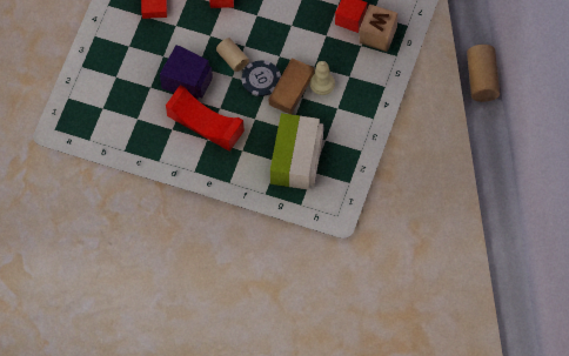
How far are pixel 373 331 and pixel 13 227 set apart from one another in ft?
1.21

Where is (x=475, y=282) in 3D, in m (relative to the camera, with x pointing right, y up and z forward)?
(0.184, -0.101, 2.305)

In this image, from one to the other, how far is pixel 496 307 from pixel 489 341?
44mm

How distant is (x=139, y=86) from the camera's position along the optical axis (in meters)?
2.40

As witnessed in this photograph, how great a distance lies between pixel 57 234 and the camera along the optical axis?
2.33 m

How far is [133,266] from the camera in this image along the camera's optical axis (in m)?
2.32

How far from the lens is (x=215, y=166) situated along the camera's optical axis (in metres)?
2.36

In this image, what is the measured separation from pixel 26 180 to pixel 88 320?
0.16m

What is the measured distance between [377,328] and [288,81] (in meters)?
0.27

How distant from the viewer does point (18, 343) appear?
7.501ft

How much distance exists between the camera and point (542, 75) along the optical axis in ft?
6.78

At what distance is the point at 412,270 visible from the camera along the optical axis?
7.583ft

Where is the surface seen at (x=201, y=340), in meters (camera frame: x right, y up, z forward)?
(-0.080, -0.156, 2.285)

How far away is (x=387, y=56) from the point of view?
2.41 meters

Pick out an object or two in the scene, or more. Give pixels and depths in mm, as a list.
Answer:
- purple toy brick (174,75): 2368 mm
- tan wooden block (289,100): 2374 mm
- white block (303,175): 2319 mm
